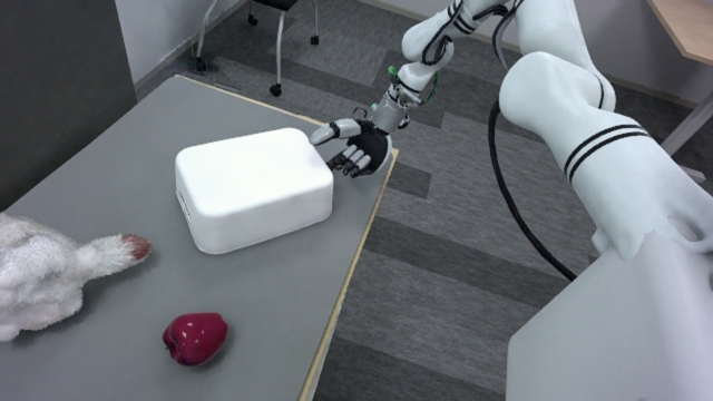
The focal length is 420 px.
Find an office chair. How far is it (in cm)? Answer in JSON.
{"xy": [289, 3], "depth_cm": 219.0}
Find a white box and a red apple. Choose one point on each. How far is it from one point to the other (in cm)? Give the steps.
White box: at (283, 173), depth ≈ 78.6 cm
Red apple: at (201, 332), depth ≈ 58.1 cm
Gap in the image plane ≈ 24.9 cm
Depth gap = 78.6 − 58.1 = 20.5 cm
Total distance = √(gap in the image plane² + depth gap²) = √(24.9² + 20.5²) = 32.3 cm
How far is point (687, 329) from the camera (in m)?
0.26
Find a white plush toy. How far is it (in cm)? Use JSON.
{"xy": [30, 255], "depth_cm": 53.5}
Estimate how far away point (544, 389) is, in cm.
39.1
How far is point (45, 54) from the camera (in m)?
0.92
